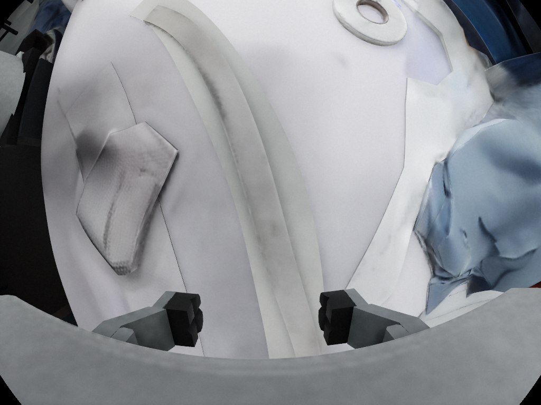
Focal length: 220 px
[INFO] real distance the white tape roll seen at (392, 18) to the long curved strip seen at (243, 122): 22.0 centimetres.
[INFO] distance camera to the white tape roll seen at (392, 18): 16.4 centimetres.
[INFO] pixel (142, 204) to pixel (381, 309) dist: 19.2 centimetres.
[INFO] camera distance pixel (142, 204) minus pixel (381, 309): 11.1 centimetres.
